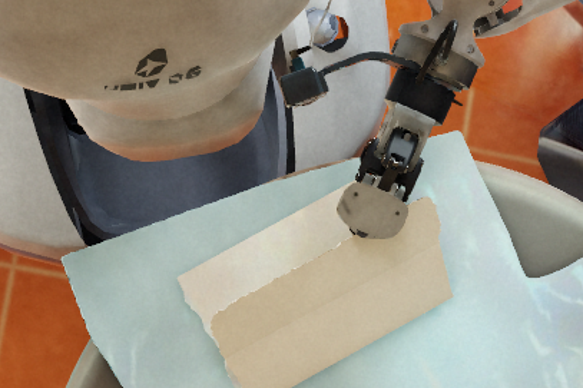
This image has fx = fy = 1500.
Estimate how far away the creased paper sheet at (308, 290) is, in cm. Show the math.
True size: about 23.3 cm
Opposite edges: (215, 343), (438, 218)
Apparent size = sqrt((438 - 215)^2 + (343 - 218)^2) = 256 px
Distance = focal length * true size / apparent size = 1500 * 23.3 / 256 = 136.5 cm
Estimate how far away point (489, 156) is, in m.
2.188
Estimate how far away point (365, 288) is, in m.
1.393
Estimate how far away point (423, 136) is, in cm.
129.7
